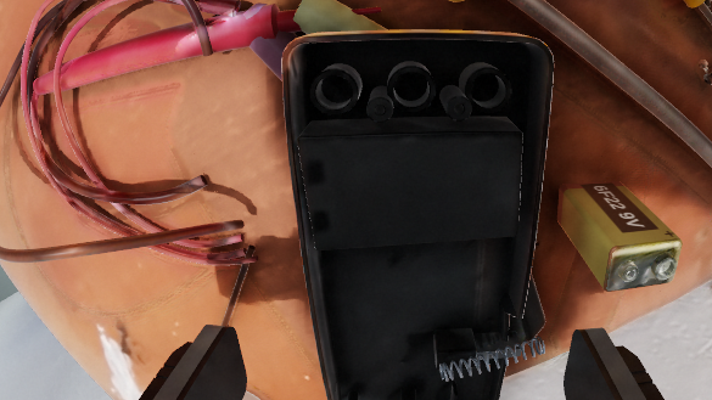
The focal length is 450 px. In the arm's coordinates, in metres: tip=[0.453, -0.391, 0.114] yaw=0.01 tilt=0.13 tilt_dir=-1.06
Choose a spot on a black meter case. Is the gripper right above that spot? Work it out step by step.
Black meter case: pixel (411, 274)
Spot straight below the gripper: (400, 267)
Gap right in the image ~ 0.004 m
Gap up in the image ~ -0.003 m
Image right, in the arm's axes = (cos(yaw), sin(yaw)) = (cos(0.01), sin(0.01)) = (1.000, 0.010)
Image up, in the arm's axes = (-sin(yaw), cos(yaw)) = (-0.010, 1.000)
Move = gap right * image right + gap up * image up = 0.004 * (1.000, 0.010) + (-0.003) * (-0.010, 1.000) = (0.004, -0.003) m
Goal = tip + move = (0.453, -0.391) + (0.004, -0.003) = (0.457, -0.394) m
Distance to move = sqrt(0.004**2 + (-0.003)**2) = 0.005 m
Lined up (within 0.02 m)? 0.005 < 0.02, so yes
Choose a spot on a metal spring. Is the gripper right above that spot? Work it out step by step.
Metal spring: pixel (443, 367)
Spot straight below the gripper: (400, 267)
Gap right in the image ~ 0.014 m
Gap up in the image ~ -0.030 m
Image right, in the arm's axes = (cos(yaw), sin(yaw)) = (cos(0.01), sin(0.01)) = (1.000, 0.010)
Image up, in the arm's axes = (-sin(yaw), cos(yaw)) = (-0.010, 1.000)
Move = gap right * image right + gap up * image up = 0.014 * (1.000, 0.010) + (-0.030) * (-0.010, 1.000) = (0.014, -0.030) m
Goal = tip + move = (0.453, -0.391) + (0.014, -0.030) = (0.467, -0.421) m
Distance to move = sqrt(0.014**2 + (-0.030)**2) = 0.033 m
Lined up (within 0.02 m)? 0.033 >= 0.02, so no
